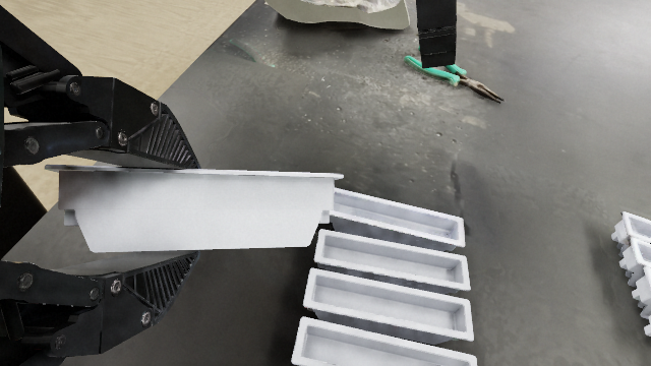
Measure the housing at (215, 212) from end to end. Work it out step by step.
Physical size ≈ 12.5 cm
Edge pixels: (58, 207), (329, 216)
Apparent size = √((329 − 58)² + (216 − 207)²) = 271 px
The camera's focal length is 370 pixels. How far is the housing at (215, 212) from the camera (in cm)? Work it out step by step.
Distance from the camera = focal length × physical size / apparent size = 370 × 12.5 / 271 = 17.1 cm
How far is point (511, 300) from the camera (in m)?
0.36
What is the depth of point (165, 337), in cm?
29.6
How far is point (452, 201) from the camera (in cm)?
42.9
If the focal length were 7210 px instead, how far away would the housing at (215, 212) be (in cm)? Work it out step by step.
Distance from the camera = focal length × physical size / apparent size = 7210 × 12.5 / 271 = 332.6 cm
